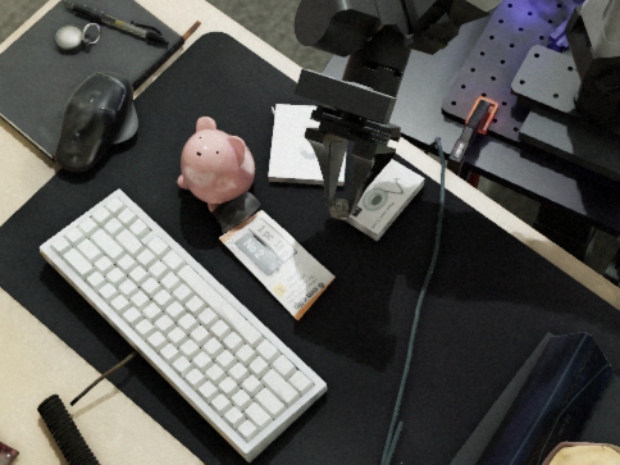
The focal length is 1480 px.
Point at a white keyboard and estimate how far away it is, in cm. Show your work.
Pixel: (195, 336)
Opposite edges: (81, 216), (290, 425)
Size in pixels = √((290 - 81)² + (425 - 216)²) = 296 px
Physical size ≈ 32.1 cm
Depth = focal length × physical size / size in pixels = 1480 × 32.1 / 296 = 160.5 cm
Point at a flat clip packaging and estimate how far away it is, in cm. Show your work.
Pixel: (281, 265)
Opposite edges: (221, 203), (316, 298)
Size in pixels = √((316 - 221)² + (298 - 203)²) = 134 px
Physical size ≈ 14.5 cm
Depth = focal length × physical size / size in pixels = 1480 × 14.5 / 134 = 160.1 cm
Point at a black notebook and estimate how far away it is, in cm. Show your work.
Pixel: (30, 89)
Opposite edges: (9, 125), (140, 5)
Size in pixels = √((140 - 9)² + (125 - 5)²) = 178 px
Physical size ≈ 21.6 cm
Depth = focal length × physical size / size in pixels = 1480 × 21.6 / 178 = 179.6 cm
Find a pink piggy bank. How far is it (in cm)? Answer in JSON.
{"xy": [220, 173], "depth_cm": 155.2}
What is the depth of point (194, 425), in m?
1.51
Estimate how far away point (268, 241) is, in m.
1.59
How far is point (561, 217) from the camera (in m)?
1.88
